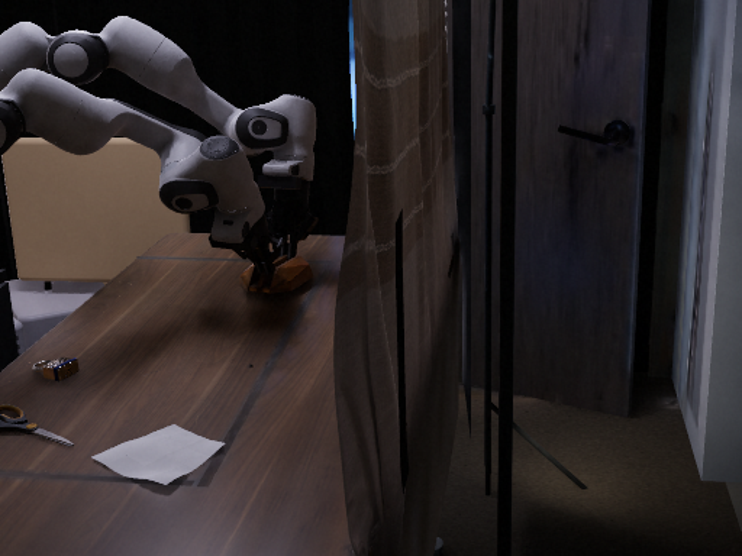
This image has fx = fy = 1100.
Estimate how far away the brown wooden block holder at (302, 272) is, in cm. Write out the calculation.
True span ≈ 15.4 cm
Edge pixels: (239, 285), (309, 267)
Apparent span = √((309 - 239)² + (285 - 267)²) = 72 px
Distance = focal length · true span / apparent span = 1100 · 15.4 / 72 = 235.3 cm
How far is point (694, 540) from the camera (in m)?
2.94
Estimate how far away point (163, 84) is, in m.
2.26
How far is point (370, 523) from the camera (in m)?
1.36
